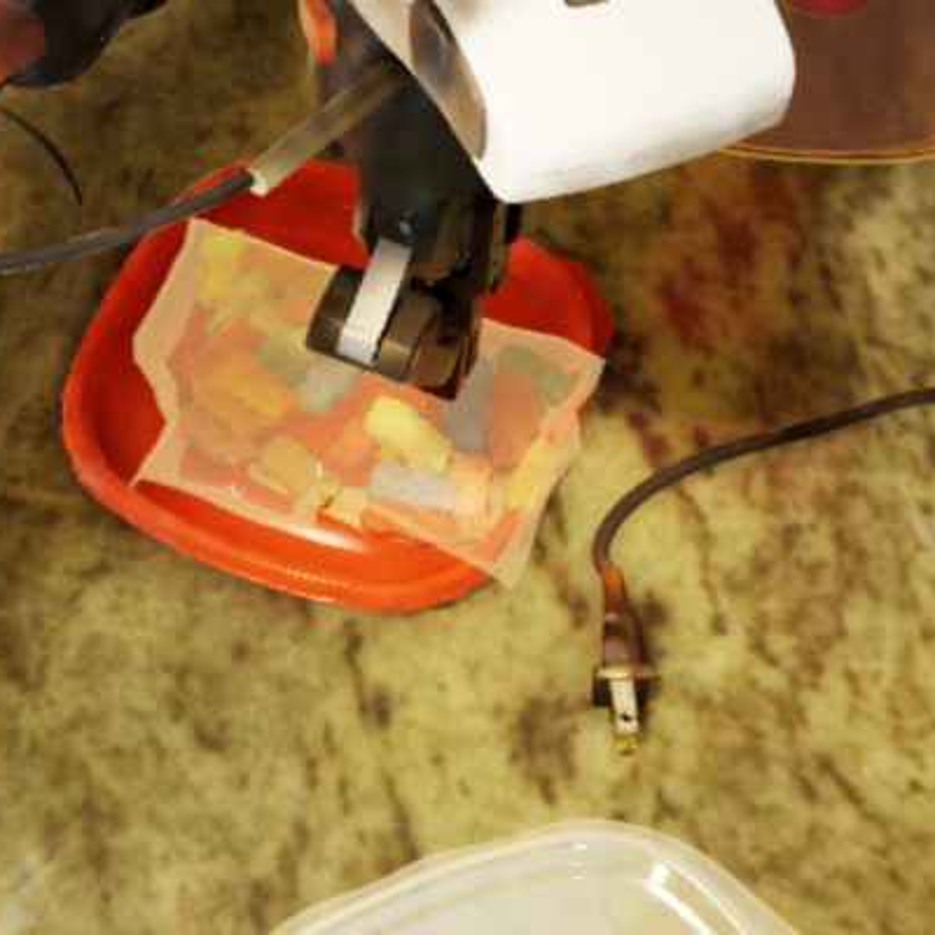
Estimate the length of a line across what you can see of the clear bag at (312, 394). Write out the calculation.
Real span: about 14.3 cm
Edges: (133, 345), (567, 466)
Span in the image = sqrt((567 - 133)^2 + (466 - 345)^2) = 451 px
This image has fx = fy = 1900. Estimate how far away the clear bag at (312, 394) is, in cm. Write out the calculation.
Distance = focal length * real span / span in the image = 1900 * 14.3 / 451 = 60.2 cm
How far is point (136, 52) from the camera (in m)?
0.691
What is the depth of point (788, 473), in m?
0.619
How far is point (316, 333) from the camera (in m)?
0.466
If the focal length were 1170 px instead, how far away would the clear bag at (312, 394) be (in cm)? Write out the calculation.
Distance = focal length * real span / span in the image = 1170 * 14.3 / 451 = 37.1 cm
